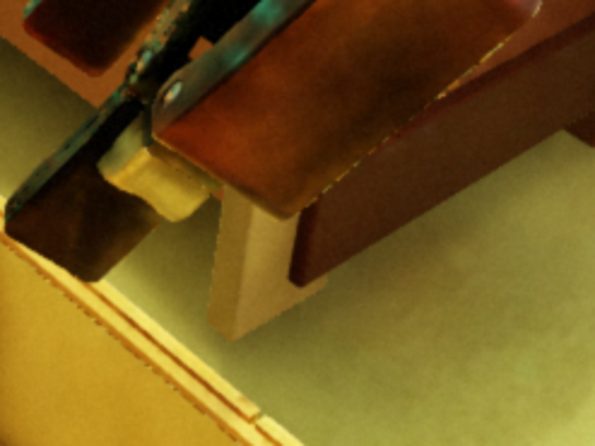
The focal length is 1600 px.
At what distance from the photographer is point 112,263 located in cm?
29.0

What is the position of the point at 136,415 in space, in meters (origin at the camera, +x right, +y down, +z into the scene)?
(-0.066, 0.079, 0.652)

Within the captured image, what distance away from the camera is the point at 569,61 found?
1.557m

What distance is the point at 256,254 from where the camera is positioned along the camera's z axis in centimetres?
135.7

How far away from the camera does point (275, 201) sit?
25.2cm

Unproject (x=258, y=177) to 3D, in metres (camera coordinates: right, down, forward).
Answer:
(-0.006, -0.007, 0.249)

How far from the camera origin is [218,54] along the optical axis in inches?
9.52

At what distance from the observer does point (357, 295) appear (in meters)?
1.513

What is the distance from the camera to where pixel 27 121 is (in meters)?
1.646

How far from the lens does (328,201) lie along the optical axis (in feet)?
4.433

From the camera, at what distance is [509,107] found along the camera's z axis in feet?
4.965

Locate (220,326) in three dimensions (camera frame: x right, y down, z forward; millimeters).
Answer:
(-68, 92, 1415)

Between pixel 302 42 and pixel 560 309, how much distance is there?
1.331m
